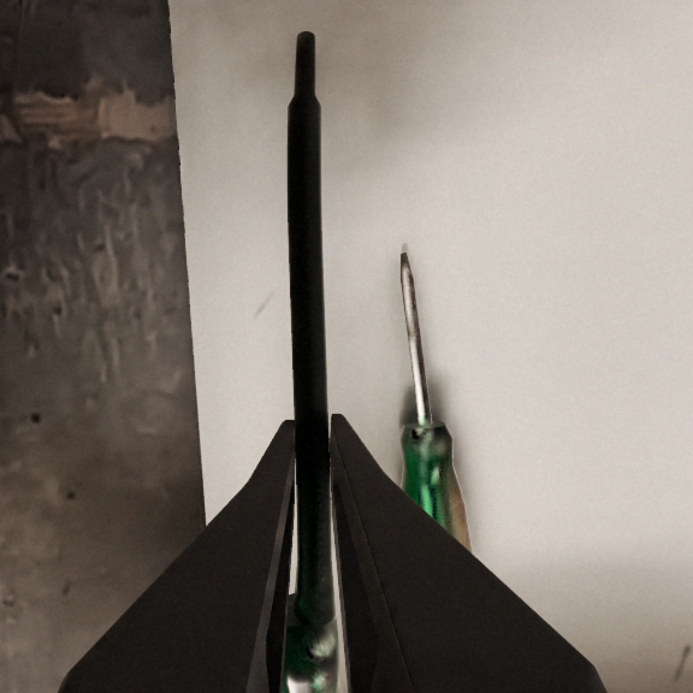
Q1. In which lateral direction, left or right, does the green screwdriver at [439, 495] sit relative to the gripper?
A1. right

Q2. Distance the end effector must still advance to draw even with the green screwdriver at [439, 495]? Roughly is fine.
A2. around 2cm

